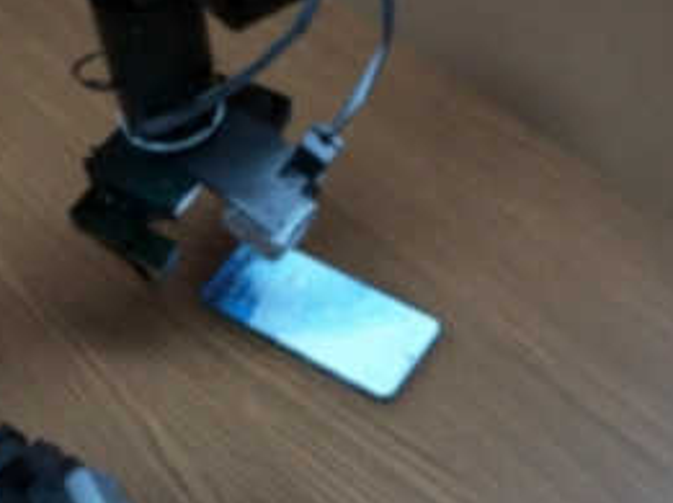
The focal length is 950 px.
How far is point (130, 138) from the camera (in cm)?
53.6
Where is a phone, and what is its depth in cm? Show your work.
Position in the image: (238, 292)
Edge pixels: (219, 267), (417, 366)
Span in the image = √((417 - 219)² + (366 - 267)²) = 221 px
Actual span ≈ 15.8 cm
Depth = focal length × actual span / span in the image = 950 × 15.8 / 221 = 67.9 cm
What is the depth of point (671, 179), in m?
0.667
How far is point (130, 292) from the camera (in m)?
0.683
